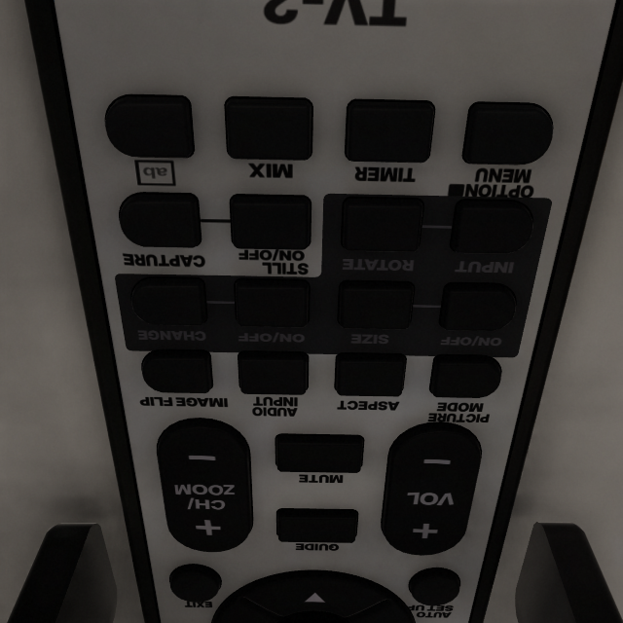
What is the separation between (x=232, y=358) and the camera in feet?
0.224

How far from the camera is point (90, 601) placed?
0.308 ft

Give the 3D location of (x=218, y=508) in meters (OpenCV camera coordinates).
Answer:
(-0.011, 0.024, 0.078)

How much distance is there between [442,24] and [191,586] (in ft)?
0.245

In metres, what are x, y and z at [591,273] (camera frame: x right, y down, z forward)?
(0.039, -0.005, 0.088)

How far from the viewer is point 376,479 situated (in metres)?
0.078

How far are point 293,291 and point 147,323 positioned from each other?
1.6 cm

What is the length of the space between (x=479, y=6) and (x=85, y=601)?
91 mm

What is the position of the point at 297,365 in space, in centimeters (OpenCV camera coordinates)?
(-0.1, 0.6, 6.7)

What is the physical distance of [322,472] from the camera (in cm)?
7.7

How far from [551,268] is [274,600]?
0.192ft

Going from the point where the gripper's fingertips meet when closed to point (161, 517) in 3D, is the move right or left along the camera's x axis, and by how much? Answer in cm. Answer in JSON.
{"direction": "left", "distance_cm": 1.9}

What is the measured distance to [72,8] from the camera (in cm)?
5.1

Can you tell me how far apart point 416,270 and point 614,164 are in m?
0.036

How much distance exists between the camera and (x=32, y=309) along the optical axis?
0.091 meters

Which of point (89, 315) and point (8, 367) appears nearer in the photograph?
point (89, 315)

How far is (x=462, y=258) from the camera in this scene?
6.2 centimetres

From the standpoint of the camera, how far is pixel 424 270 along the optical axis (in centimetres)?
6.3

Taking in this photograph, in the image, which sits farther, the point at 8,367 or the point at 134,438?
the point at 8,367

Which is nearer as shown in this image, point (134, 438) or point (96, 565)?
point (134, 438)

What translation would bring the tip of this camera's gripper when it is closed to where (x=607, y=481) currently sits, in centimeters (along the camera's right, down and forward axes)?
(5.1, -0.7, 0.1)

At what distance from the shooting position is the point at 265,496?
79 millimetres

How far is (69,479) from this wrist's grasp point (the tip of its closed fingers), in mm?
42

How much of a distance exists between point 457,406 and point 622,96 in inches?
1.65
